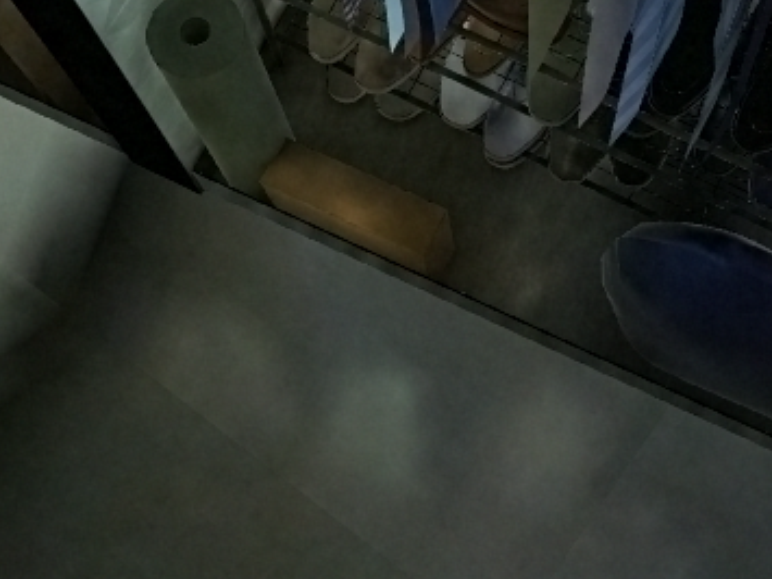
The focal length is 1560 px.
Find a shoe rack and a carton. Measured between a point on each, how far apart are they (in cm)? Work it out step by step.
Shoe rack: at (703, 194), depth ≈ 224.2 cm
Carton: at (351, 199), depth ≈ 232.9 cm
Gap in the image plane ≈ 51.5 cm
Depth gap = 232.9 - 224.2 = 8.7 cm
Total distance = √(gap in the image plane² + depth gap²) = √(51.5² + 8.7²) = 52.2 cm
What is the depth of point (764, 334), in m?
1.991
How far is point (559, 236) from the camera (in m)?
2.551
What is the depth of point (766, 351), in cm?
202.1
